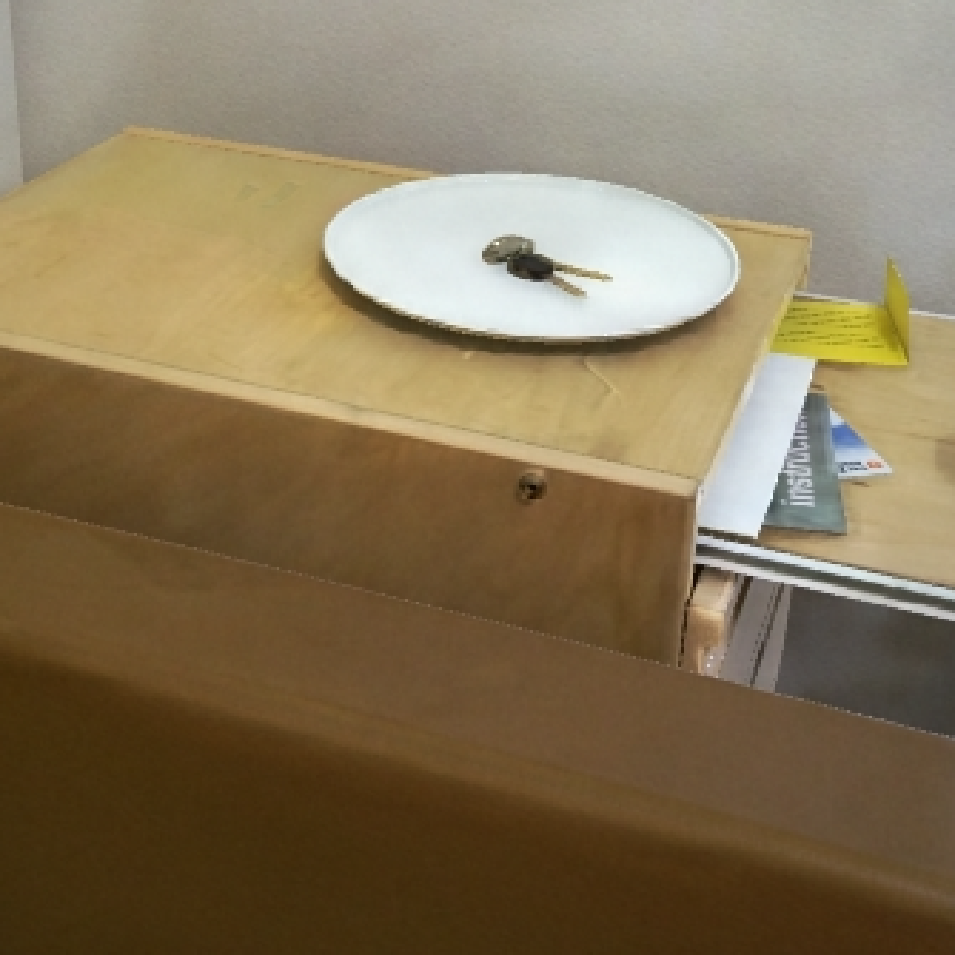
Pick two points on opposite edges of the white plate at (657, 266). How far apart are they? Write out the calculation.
True size ≈ 26.4 cm
Edge pixels: (325, 257), (737, 257)
Size in pixels = 737 - 325 = 412 px
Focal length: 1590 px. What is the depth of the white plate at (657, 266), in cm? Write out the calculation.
Distance from the camera = focal length · true size / size in pixels = 1590 · 26.4 / 412 = 101.9 cm
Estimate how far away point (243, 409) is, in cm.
85.9
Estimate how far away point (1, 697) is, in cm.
74.4
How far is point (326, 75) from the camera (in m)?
1.325
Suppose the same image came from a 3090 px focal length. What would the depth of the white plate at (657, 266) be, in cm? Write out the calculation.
Distance from the camera = focal length · true size / size in pixels = 3090 · 26.4 / 412 = 198.0 cm
